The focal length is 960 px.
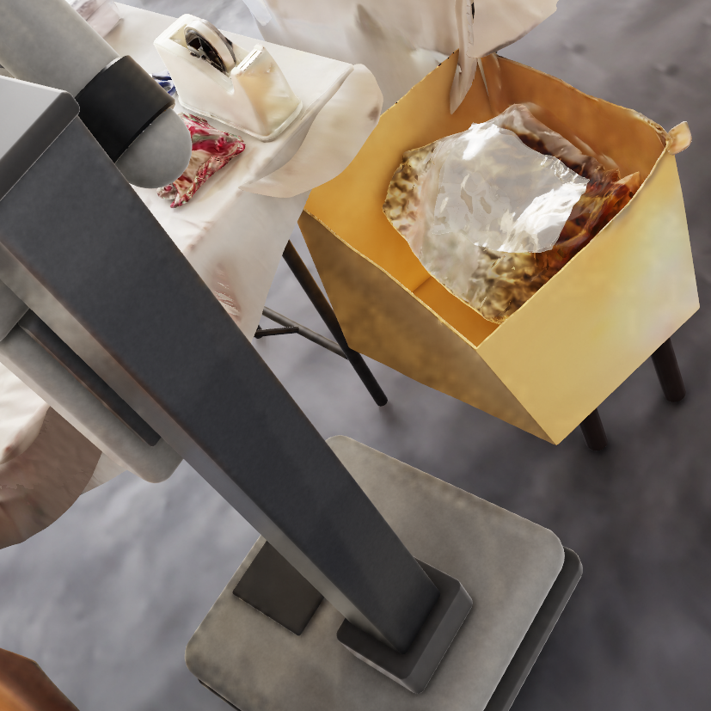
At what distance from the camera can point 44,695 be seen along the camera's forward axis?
1.171 metres

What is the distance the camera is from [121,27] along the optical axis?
5.147ft

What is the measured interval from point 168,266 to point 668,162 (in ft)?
2.519

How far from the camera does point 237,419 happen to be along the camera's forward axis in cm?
90.1

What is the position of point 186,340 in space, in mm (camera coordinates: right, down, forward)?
(-144, -12, 815)

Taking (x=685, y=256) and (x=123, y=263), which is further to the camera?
(x=685, y=256)

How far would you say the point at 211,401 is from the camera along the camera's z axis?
2.838ft

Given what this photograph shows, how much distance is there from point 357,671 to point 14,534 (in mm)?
568

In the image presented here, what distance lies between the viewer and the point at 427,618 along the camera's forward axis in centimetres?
135.8

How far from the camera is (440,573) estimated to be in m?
1.392

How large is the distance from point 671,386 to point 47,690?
3.642 ft

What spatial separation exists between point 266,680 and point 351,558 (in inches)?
17.53

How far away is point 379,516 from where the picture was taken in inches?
45.94

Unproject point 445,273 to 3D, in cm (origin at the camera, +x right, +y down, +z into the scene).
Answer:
(13.7, -12.4, 146.3)

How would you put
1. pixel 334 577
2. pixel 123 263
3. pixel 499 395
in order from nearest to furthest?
1. pixel 123 263
2. pixel 334 577
3. pixel 499 395

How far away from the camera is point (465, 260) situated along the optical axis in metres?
1.444

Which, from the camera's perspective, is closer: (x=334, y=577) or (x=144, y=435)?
(x=144, y=435)

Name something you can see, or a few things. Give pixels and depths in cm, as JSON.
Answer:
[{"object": "small stool", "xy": [676, 383], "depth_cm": 167.6}, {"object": "clear plastic packaging", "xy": [524, 205], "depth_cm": 137.8}, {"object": "cream tape dispenser", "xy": [218, 76], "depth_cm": 125.2}]
